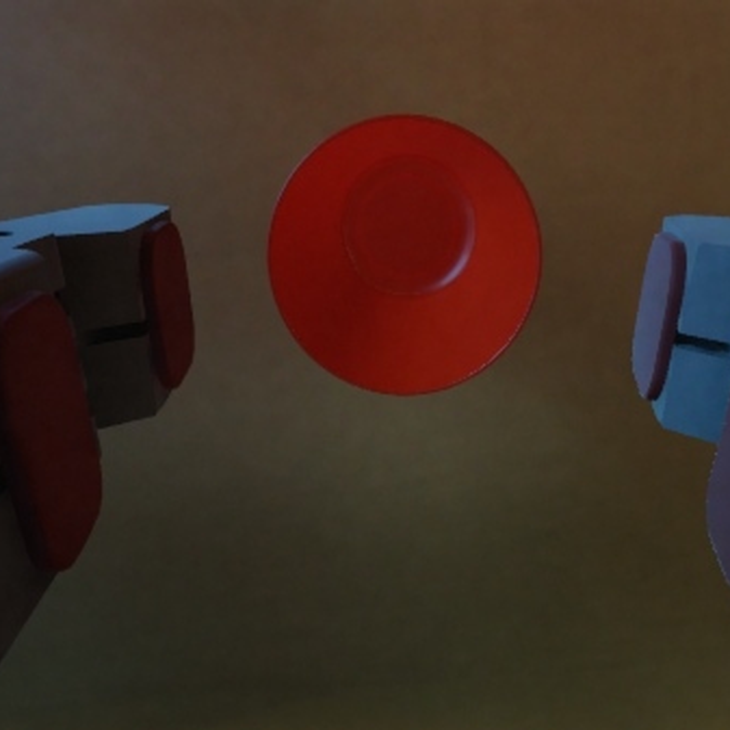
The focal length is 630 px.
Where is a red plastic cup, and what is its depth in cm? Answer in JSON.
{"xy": [382, 243], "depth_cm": 25.6}
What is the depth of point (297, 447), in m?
0.298
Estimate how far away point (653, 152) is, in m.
0.243
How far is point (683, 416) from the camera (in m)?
0.116
